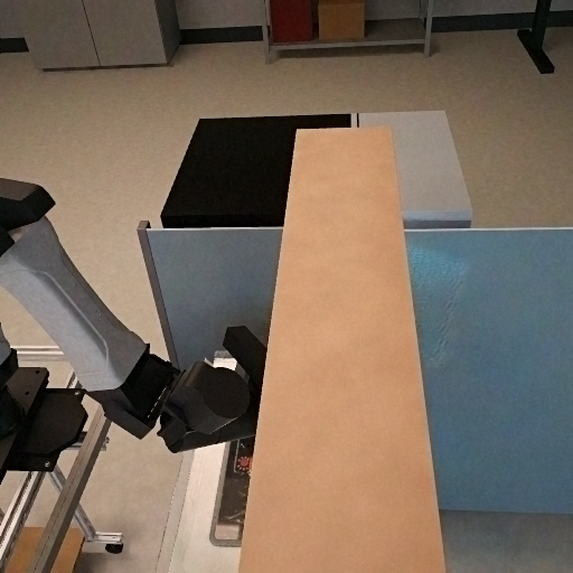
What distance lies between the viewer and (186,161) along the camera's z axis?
1.225 meters

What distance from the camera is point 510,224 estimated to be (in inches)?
94.18

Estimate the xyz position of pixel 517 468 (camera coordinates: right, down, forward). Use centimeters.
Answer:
(53.5, 42.1, 138.7)

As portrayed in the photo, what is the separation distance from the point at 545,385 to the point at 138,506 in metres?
1.056

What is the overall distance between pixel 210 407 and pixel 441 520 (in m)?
1.106

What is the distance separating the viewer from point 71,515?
30.16 inches

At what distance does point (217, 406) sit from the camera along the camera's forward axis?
1.983 ft

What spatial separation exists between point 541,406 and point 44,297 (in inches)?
41.69

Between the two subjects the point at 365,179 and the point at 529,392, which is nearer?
the point at 365,179

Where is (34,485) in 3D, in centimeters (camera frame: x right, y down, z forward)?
(-33.3, 26.2, 79.2)

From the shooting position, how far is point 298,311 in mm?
482

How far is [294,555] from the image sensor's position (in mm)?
334

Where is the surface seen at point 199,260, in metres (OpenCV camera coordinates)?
(-0.159, -0.048, 1.098)

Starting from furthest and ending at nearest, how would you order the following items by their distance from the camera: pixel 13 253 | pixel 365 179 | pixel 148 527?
pixel 148 527, pixel 365 179, pixel 13 253

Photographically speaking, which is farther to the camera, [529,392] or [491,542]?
[491,542]

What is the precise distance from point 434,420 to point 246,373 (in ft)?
2.480

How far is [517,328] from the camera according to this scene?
3.730 ft

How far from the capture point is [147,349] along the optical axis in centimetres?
65.6

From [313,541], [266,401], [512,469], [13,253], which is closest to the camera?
[313,541]

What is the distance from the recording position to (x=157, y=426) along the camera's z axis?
1770 millimetres

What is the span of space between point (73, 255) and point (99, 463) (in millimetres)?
1037

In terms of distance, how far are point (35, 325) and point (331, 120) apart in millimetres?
1388
